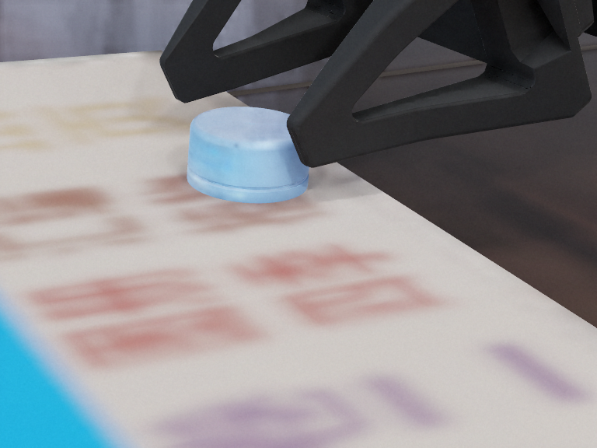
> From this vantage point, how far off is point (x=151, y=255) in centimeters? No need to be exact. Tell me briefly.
The distance between the lens and point (x=151, y=255) is 33cm.
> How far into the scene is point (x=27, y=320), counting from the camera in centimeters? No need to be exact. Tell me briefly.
From the viewpoint of this photo, point (x=27, y=320) is 30cm away.
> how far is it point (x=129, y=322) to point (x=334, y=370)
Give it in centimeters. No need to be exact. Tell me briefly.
distance from point (x=129, y=322) to point (x=334, y=370) is roughly 4cm
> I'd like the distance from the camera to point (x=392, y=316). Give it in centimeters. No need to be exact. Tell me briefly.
The camera sees point (x=392, y=316) at a depth of 31cm.
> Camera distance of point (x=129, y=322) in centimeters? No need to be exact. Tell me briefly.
The depth of point (x=129, y=322) is 30cm.
